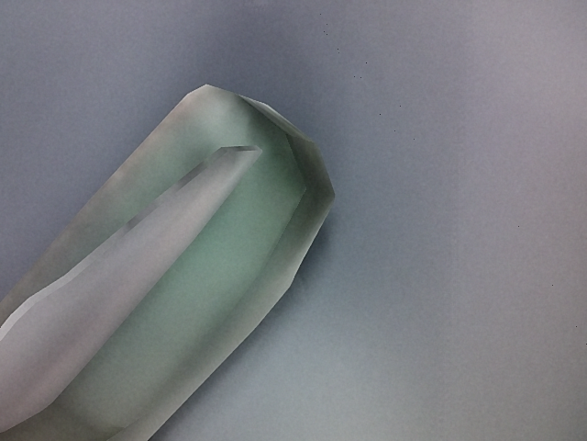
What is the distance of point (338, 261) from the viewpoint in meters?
0.57

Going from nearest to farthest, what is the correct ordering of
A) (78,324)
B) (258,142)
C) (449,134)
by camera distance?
(78,324)
(258,142)
(449,134)

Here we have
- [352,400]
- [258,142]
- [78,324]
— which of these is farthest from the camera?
[352,400]

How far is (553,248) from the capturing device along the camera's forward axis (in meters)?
0.58

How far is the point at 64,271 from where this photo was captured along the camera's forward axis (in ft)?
1.64

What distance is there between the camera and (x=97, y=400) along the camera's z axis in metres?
0.49

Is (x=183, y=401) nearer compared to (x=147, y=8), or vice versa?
(x=183, y=401)

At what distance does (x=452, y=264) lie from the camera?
57.2cm

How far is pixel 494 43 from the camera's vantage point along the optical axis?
0.61 meters

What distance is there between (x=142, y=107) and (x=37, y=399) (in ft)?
0.44

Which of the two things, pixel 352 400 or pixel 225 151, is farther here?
pixel 352 400

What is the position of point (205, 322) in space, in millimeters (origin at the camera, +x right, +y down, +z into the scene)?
(-22, 26, 496)

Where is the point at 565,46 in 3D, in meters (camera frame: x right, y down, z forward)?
(0.086, -0.055, 0.612)

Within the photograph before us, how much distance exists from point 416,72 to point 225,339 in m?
0.13

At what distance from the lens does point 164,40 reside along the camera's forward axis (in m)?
0.60

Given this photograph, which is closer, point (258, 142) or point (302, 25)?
point (258, 142)

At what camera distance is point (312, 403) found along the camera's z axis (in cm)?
54.7

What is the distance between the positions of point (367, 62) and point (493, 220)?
65mm

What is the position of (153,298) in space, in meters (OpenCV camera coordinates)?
(-0.036, 0.020, 0.495)

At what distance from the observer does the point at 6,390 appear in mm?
452

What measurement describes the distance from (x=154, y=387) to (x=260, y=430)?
57 millimetres

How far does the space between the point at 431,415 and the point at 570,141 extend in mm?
103

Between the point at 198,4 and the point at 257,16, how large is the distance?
0.02 metres
